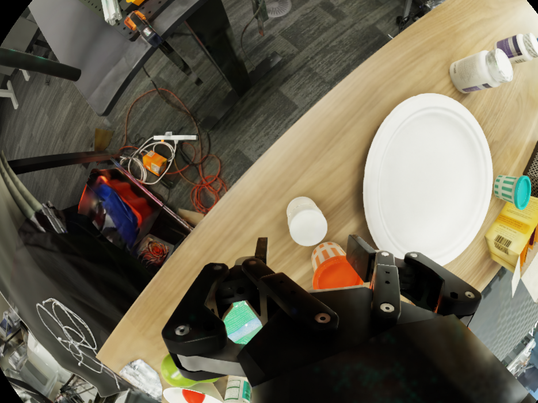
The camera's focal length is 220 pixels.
Q1. How would you describe where the spot at pixel (384, 134) is, relative to the fingers, on all three gripper axes?
A1. Right by 8.4 cm; up by 9.1 cm; forward by 4.3 cm

Q2. How would you describe where the white plate at (423, 214) is, relative to the fingers, on all three gripper axes?
A2. Right by 16.3 cm; up by 0.2 cm; forward by 6.0 cm

Q3. How would you describe where the yellow open box at (506, 239) is, relative to the fingers, on all three gripper axes?
A3. Right by 32.2 cm; down by 2.8 cm; forward by 1.2 cm

Q4. How would you describe where the white pill bottle at (468, 80) is, relative to the fingers, on all three gripper axes?
A4. Right by 21.0 cm; up by 17.7 cm; forward by 3.1 cm

Q5. How would you describe where the spot at pixel (191, 3) is, relative to the fingers, on all three gripper axes?
A5. Left by 16.3 cm; up by 34.9 cm; forward by 17.9 cm

Q6. Figure out whether the spot at pixel (511, 222) lies left or right of the hand.
A6. Right

